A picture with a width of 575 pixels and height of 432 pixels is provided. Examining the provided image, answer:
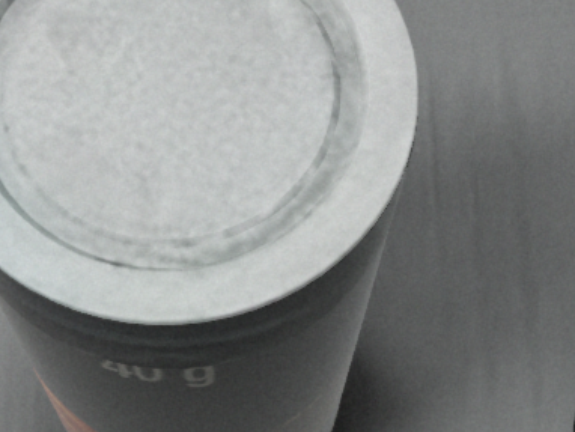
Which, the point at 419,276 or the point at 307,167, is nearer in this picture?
the point at 307,167

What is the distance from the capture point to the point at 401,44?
0.361ft

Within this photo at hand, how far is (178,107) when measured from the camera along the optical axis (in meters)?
0.108

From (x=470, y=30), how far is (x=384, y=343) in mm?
54

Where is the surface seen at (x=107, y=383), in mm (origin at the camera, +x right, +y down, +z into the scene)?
(-16, 15, 121)

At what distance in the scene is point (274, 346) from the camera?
0.114 m

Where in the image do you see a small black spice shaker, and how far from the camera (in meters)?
[253, 416], 0.134 meters

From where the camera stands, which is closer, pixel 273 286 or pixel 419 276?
pixel 273 286

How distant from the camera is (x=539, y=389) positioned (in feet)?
0.639

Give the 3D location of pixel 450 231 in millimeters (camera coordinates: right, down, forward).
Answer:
(24, 2, 203)

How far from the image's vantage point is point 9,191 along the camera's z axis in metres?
0.105

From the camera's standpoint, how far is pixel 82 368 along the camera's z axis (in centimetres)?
11.9

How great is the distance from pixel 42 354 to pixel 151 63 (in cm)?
3.2

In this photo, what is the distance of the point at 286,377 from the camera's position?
126 mm

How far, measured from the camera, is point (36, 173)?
0.345ft

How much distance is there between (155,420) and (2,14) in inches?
1.70

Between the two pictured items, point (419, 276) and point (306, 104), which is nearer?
point (306, 104)
